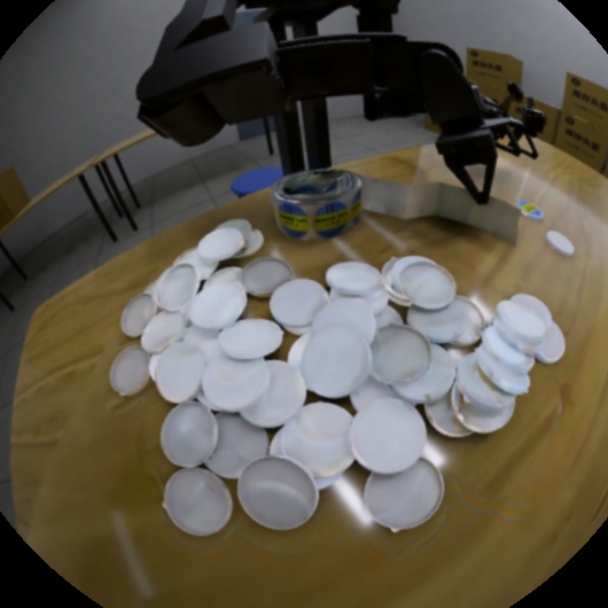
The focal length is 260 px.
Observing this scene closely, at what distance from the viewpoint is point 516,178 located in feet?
1.309

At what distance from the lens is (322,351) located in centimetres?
19.4

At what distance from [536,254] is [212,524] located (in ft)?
1.506

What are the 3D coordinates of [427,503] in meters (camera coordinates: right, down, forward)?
(0.082, 0.137, 0.129)

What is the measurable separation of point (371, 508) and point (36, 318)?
0.562 metres

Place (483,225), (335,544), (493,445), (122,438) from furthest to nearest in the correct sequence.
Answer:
(483,225) → (122,438) → (493,445) → (335,544)

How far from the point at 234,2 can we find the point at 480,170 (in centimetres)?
59.6

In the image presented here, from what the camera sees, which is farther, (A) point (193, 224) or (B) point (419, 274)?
(A) point (193, 224)

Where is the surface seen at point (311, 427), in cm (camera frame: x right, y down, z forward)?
(0.5, 8.5, 16.8)

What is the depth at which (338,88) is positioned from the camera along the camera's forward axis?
0.214 m

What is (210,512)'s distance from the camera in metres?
0.140

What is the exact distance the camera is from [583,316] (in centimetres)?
18.4

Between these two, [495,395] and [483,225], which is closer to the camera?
[495,395]

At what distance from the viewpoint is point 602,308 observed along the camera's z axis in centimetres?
18.1

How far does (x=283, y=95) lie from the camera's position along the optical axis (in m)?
0.222

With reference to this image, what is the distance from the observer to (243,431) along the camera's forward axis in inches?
6.90

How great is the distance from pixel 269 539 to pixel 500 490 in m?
0.167

